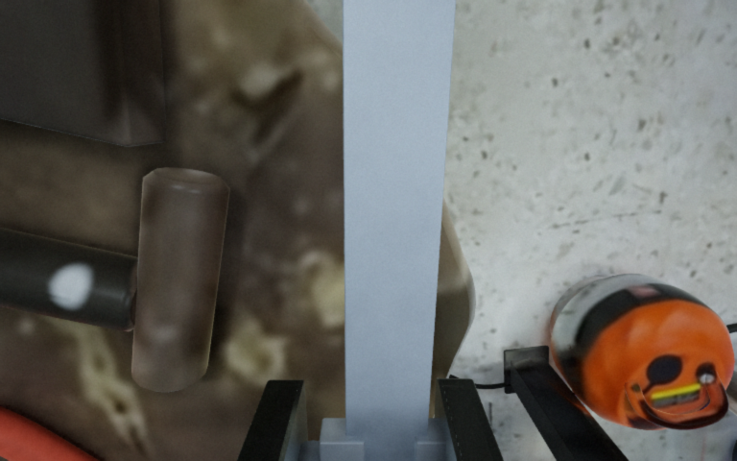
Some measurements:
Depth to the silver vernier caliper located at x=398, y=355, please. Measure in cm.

Close to 6.8 cm.

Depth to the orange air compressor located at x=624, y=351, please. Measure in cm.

Close to 43.1 cm.

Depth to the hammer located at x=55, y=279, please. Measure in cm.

Close to 9.8 cm.

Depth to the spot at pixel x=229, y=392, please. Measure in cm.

Close to 13.2 cm.

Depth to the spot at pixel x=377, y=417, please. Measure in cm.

Close to 7.2 cm.

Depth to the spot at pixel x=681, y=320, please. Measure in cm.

Close to 42.2 cm.

